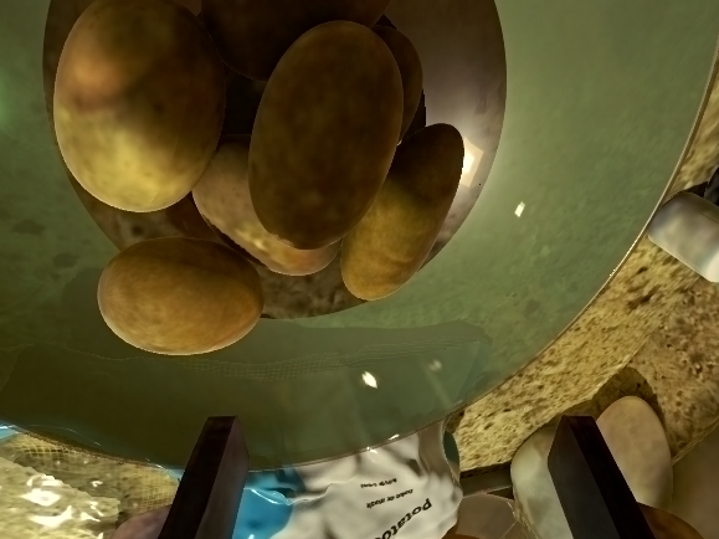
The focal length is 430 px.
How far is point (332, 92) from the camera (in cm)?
13.1
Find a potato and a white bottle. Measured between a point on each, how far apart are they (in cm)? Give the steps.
Potato: pixel (153, 278), depth ≈ 16.7 cm
White bottle: pixel (681, 219), depth ≈ 33.4 cm
Gap in the image plane ≈ 32.5 cm
Depth gap = 33.4 - 16.7 = 16.7 cm
Total distance = √(gap in the image plane² + depth gap²) = √(32.5² + 16.7²) = 36.5 cm
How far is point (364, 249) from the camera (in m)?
0.218
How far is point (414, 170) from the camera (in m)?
0.204
